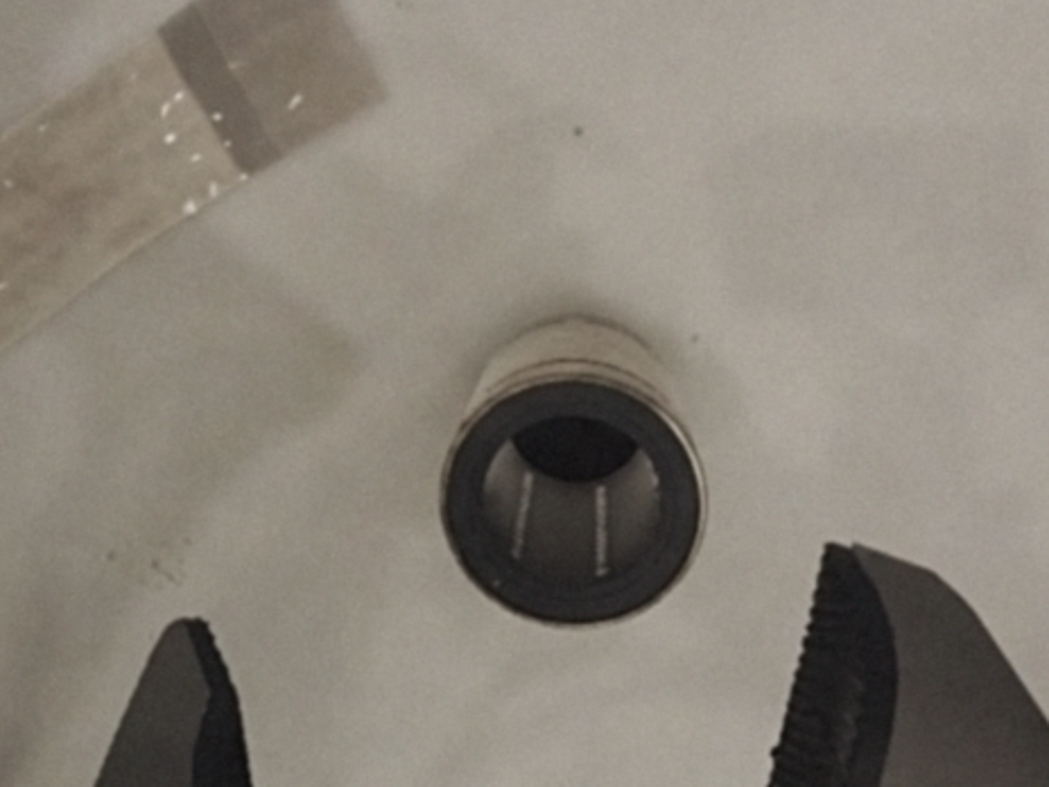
* **grip width for the metal cylinder linear bearing @ [575, 362]:** 5.1 centimeters
* **depth to the metal cylinder linear bearing @ [575, 362]:** 21.1 centimeters
